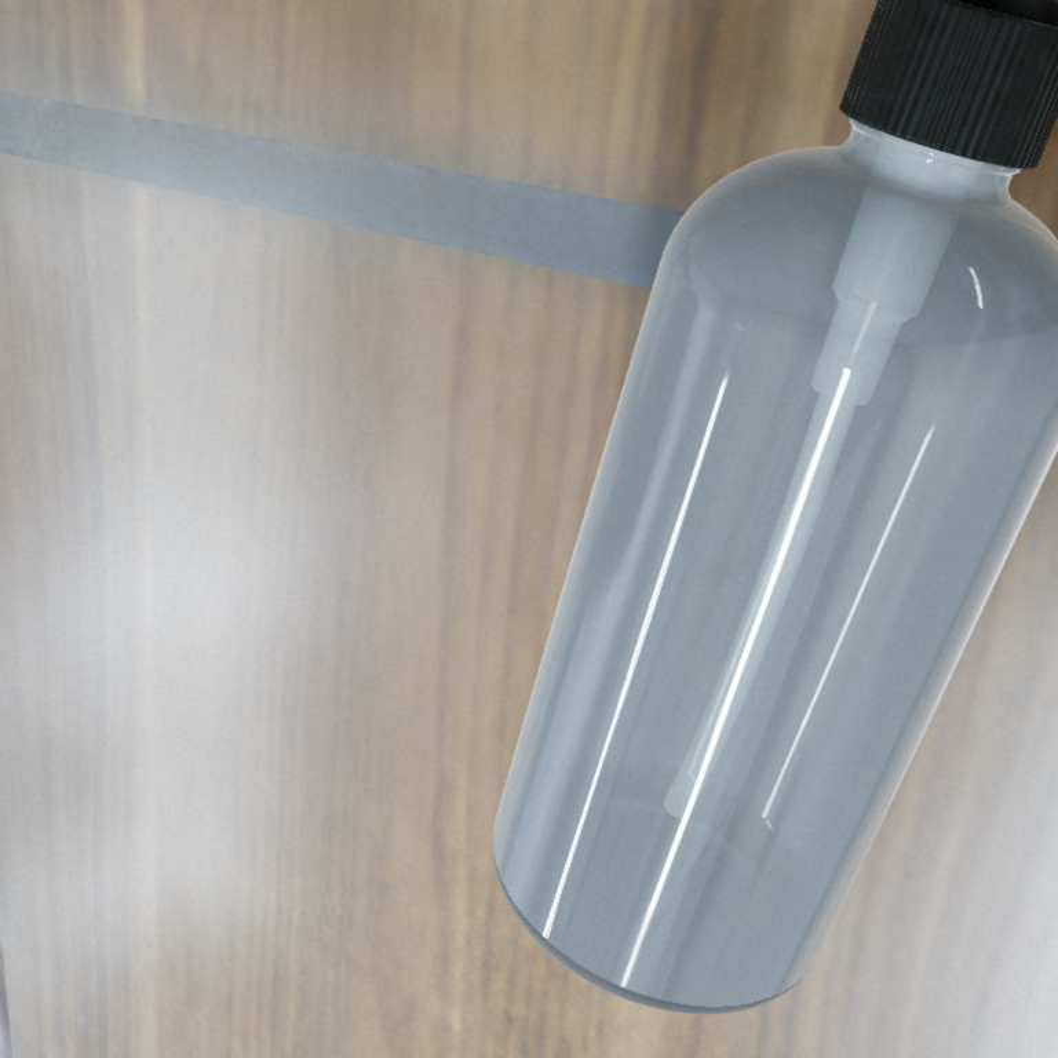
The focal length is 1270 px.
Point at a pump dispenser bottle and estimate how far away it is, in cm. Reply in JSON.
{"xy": [752, 645], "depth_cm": 19.5}
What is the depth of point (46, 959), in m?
0.459
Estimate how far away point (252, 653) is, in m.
0.356
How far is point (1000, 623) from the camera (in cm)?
24.5
